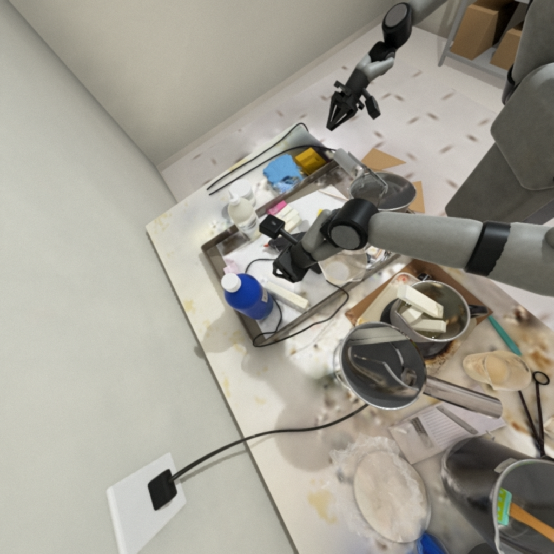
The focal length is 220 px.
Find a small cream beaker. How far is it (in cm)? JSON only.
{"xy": [503, 365], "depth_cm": 48.1}
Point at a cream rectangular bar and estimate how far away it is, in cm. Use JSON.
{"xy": [273, 288], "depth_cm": 67.8}
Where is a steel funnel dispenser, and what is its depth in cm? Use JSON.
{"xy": [370, 373], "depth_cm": 46.7}
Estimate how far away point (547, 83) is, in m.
0.388
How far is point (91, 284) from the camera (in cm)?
46.4
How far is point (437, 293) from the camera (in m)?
0.497
